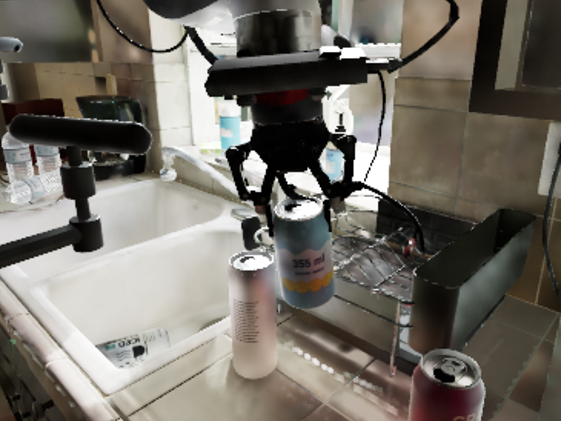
Q1. i need the depth for the dish rack cutlery holder @ (440, 317)
Report lengths in centimeters.
A1. about 48.1 cm

Q2. Pick the nearer of the blue drink can @ (315, 254) and the clear plastic water bottle @ (19, 192).
A2. the blue drink can

Q3. The red can @ (454, 406) — depth in centimeters?
A3. about 37.7 cm

Q4. The spot at pixel (380, 66) is it farther from camera than the spot at pixel (234, 102)?
A4. no

